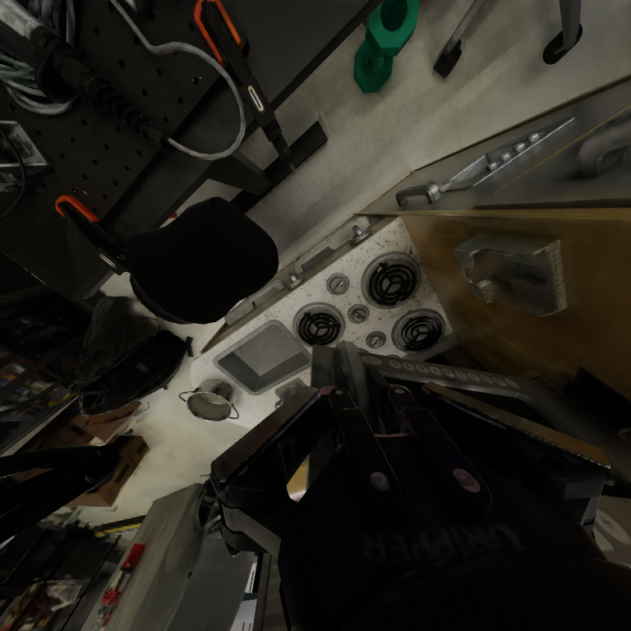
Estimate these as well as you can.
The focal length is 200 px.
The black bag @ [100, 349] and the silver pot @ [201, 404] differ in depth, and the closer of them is the silver pot.
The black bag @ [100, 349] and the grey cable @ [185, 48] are 1113 mm apart.
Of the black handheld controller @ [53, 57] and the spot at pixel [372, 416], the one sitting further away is the black handheld controller @ [53, 57].
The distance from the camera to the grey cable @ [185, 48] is 163 mm.
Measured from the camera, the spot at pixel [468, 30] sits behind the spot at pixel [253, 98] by 463 mm.
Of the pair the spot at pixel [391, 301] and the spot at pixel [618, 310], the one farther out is the spot at pixel [391, 301].
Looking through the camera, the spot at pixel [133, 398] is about 1000 mm away.
